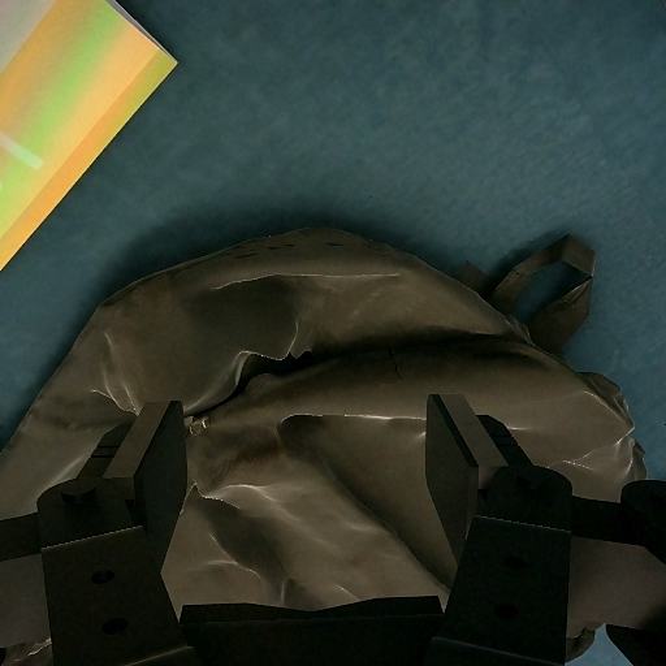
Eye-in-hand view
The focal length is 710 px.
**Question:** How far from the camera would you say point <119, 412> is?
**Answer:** Maybe 37.8 centimetres.

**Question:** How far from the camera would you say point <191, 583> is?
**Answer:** Maybe 44.1 centimetres.

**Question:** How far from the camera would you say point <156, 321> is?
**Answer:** Maybe 30.3 centimetres.

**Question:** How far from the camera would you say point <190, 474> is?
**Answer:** Maybe 39.6 centimetres.

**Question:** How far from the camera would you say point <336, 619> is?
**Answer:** Maybe 8.2 centimetres.

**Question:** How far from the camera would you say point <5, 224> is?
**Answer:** Maybe 32.2 centimetres.

